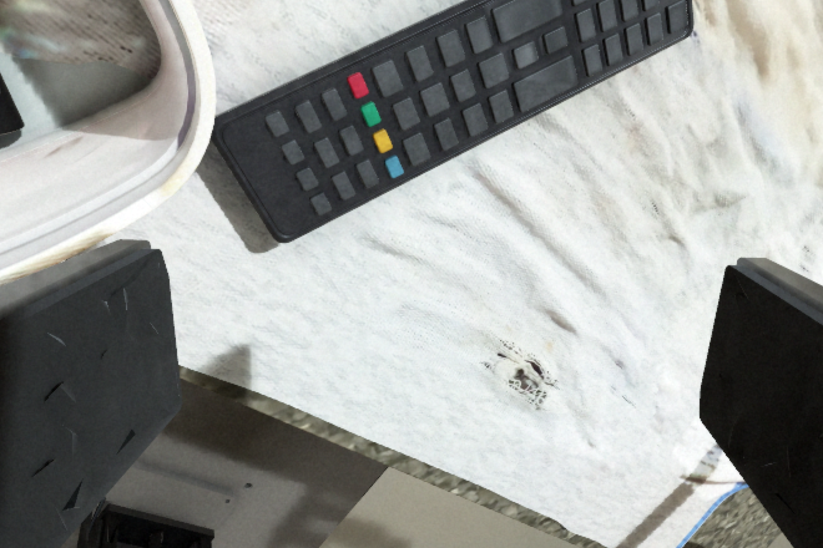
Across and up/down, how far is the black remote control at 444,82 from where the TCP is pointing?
The offset is 0.2 centimetres left and 3.5 centimetres up.

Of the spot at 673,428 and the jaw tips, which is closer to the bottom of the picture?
The spot at 673,428 is nearer the bottom of the picture than the jaw tips.

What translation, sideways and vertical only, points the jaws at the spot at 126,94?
Translate 9.4 centimetres left and 3.2 centimetres up.

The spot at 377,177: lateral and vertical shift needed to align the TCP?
Just 2.4 centimetres left and 0.6 centimetres up.

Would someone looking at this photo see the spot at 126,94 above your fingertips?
Yes.

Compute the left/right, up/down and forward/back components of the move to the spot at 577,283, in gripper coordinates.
In the gripper's frame, the offset from the fingertips to the spot at 577,283 is 5.8 centimetres right, 5.4 centimetres down and 18.3 centimetres forward.

